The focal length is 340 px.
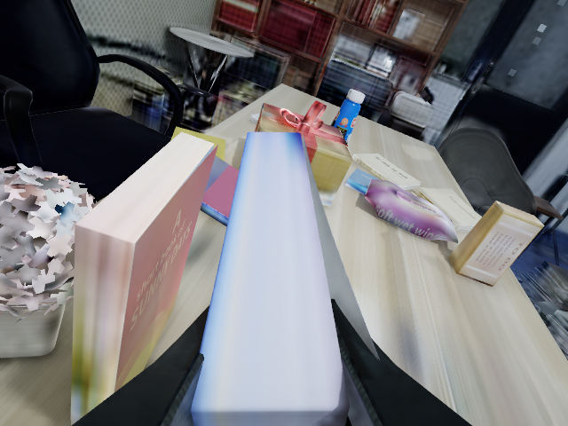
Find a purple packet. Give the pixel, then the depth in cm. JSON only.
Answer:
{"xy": [378, 191], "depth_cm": 77.6}

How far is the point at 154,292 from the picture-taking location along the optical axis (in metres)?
0.256

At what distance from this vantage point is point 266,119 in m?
0.711

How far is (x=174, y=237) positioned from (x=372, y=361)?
0.215 m

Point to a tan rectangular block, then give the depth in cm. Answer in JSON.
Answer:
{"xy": [491, 236], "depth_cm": 65.4}

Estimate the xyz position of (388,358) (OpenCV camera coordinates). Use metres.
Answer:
(0.020, 0.029, 0.066)

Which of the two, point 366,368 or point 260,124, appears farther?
point 260,124

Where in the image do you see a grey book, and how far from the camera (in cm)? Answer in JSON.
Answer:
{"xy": [284, 254], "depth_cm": 9.3}

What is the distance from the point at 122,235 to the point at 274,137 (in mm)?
90

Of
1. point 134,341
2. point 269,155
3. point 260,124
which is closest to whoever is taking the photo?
point 269,155

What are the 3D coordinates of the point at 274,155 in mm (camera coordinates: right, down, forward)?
(-4, -26, 151)

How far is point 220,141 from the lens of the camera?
2.720ft

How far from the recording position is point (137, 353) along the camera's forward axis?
0.269m

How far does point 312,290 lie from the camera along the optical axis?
0.268 feet

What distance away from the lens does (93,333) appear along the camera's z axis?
0.205m

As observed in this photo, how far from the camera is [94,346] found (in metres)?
0.211

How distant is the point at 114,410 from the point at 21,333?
308mm

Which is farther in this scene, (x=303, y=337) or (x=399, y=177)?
(x=399, y=177)

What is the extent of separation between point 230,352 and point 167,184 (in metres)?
0.171

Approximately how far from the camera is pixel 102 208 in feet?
0.588
